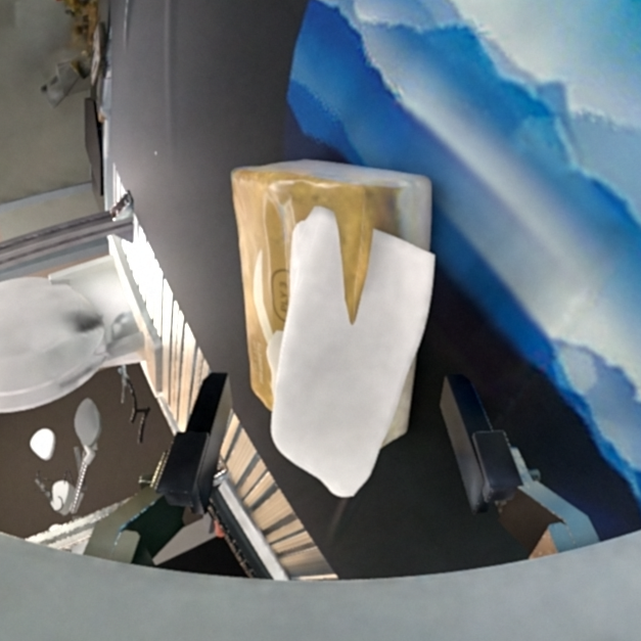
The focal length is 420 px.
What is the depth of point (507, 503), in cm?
10.9
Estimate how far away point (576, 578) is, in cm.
6.7
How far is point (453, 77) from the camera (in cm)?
14.0
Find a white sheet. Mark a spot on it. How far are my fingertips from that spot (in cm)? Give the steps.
Where the fingertips would meet: at (336, 390), depth ≈ 16.1 cm
White sheet: at (319, 392), depth ≈ 17.3 cm
Ahead = object depth − fingertip depth = 17.3 − 16.1 = 1.2 cm
Right of the fingertips ≈ -0.7 cm
Down from the fingertips ≈ 0.3 cm
Straight-line distance = √(ahead² + right² + down²) = √(1.2² + (-0.7)² + 0.3²) = 1.4 cm
